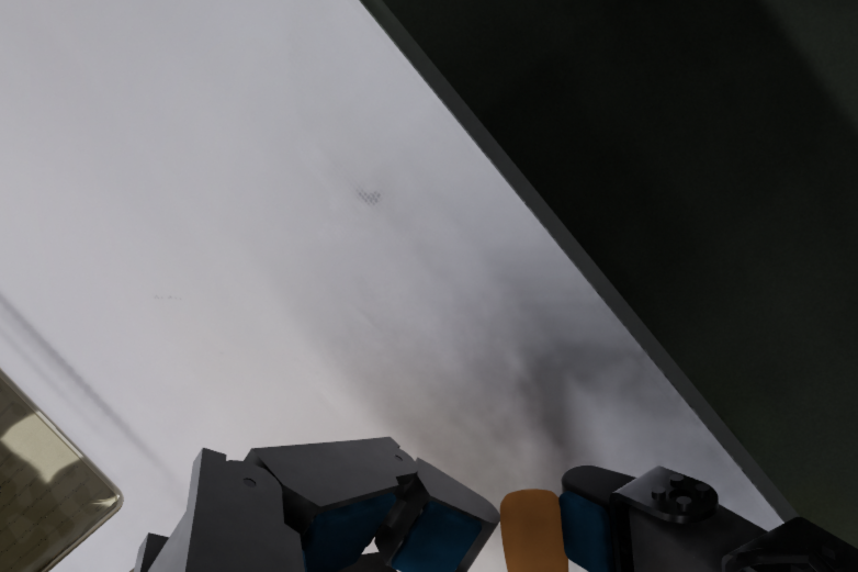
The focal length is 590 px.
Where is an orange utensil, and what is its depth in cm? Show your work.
Position in the image: (541, 531)
Edge pixels: (501, 537), (561, 528)
Apparent span = sqrt((561 - 501)^2 + (537 - 528)^2) = 61 px
Real span: about 1.9 cm
Depth = focal length * real span / apparent span = 590 * 1.9 / 61 = 18.4 cm
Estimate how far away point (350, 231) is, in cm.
22.6
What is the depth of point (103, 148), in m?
0.23
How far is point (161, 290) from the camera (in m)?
0.25
